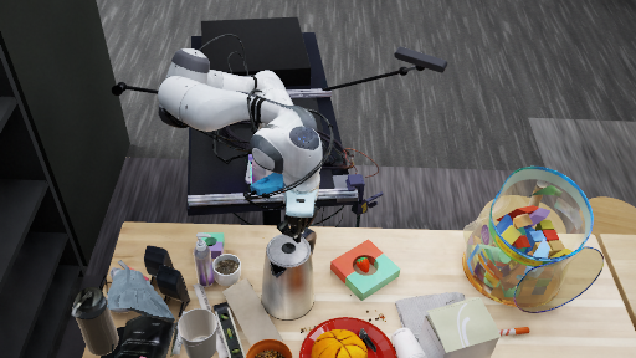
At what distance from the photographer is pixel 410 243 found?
1.987 m

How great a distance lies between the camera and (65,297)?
111.99 inches

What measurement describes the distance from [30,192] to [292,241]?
1.391m

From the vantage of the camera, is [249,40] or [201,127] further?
[249,40]

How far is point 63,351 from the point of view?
275.2 centimetres

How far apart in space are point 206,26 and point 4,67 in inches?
35.27

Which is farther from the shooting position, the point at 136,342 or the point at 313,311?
the point at 313,311

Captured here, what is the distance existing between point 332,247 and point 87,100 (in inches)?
65.21

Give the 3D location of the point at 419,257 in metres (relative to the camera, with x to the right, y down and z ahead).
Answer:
(0.313, 0.244, 1.944)

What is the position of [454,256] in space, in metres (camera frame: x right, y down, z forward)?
(0.423, 0.242, 1.954)

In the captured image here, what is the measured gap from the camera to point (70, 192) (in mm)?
2824

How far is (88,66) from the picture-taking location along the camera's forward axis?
9.843ft

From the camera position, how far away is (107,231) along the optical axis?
3240 mm

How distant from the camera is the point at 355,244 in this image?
6.476ft

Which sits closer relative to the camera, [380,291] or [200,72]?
[200,72]

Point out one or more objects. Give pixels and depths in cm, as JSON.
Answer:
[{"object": "purple pump bottle", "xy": [204, 274], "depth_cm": 178.2}, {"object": "silver kettle", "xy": [287, 297], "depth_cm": 169.5}, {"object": "small white plant pot", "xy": [230, 265], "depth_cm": 184.7}, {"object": "flat beige slab", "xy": [245, 300], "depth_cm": 178.6}, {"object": "large green block", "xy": [388, 266], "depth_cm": 186.7}, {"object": "red block", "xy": [364, 249], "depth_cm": 191.3}]

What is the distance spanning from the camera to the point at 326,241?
1.976m

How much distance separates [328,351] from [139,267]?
652 mm
